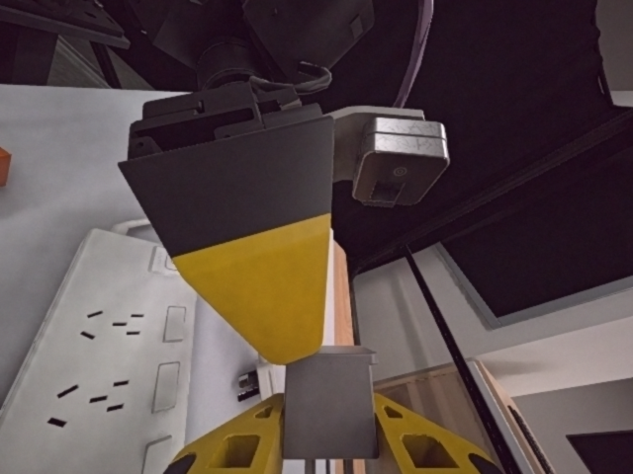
> For the point at <267, 46> and the point at <329, 288>, whose distance to the camera is larger? Answer in a sentence.
The more distant is the point at <329, 288>.
> the point at <143, 38> further from lens than the point at <363, 143>
Reply YES or NO.
YES
> What's farther from the viewpoint: the point at <514, 349> or the point at <305, 381>? Answer in a sentence.
The more distant is the point at <514, 349>.
